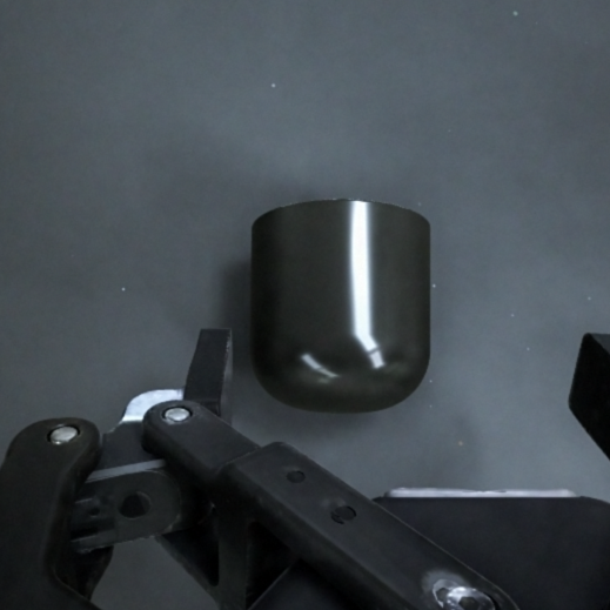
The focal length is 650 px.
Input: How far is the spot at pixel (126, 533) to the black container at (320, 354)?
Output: 0.067 meters
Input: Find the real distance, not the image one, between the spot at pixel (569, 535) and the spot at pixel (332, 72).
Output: 0.184 meters
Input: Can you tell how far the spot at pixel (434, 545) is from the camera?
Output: 0.079 meters
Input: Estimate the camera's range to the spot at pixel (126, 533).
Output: 0.111 meters
